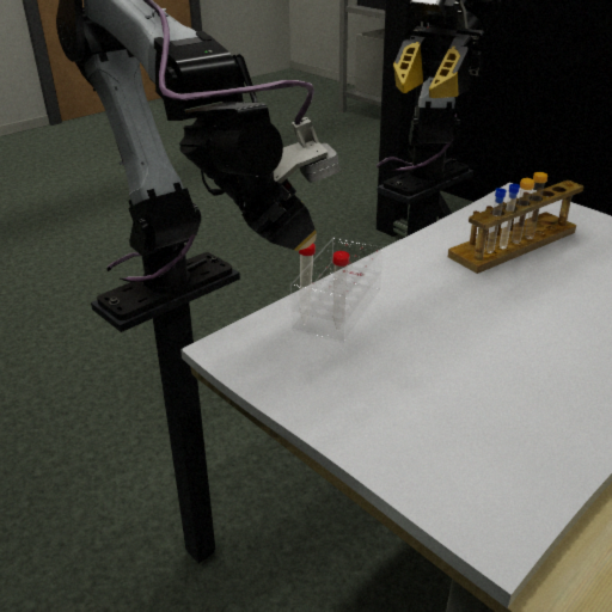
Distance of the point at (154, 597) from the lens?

Around 1.269 m.

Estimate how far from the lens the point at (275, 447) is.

Around 1.592 m.

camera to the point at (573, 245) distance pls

Around 1.149 m.

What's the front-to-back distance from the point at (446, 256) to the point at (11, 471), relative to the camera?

Around 0.412 m.

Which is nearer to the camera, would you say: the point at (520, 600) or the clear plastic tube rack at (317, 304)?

The point at (520, 600).

